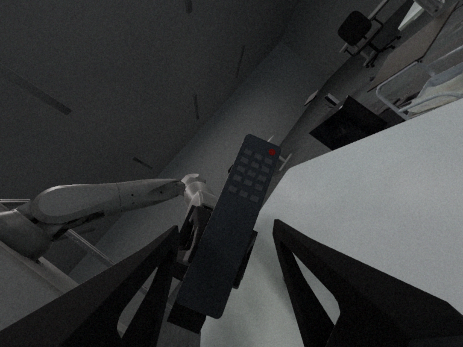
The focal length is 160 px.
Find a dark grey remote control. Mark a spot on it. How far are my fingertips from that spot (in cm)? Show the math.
Where the fingertips would meet: pixel (226, 230), depth ≈ 11.2 cm
Dark grey remote control: pixel (207, 285), depth ≈ 12.2 cm
Forward = object depth - fingertip depth = 12.2 - 11.2 = 1.0 cm
Right of the fingertips ≈ -1.5 cm
Down from the fingertips ≈ 4.6 cm
Straight-line distance = √(forward² + right² + down²) = √(1.0² + (-1.5)² + 4.6²) = 4.9 cm
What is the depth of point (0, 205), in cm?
49.6
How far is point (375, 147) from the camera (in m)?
0.373
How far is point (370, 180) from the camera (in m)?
0.321
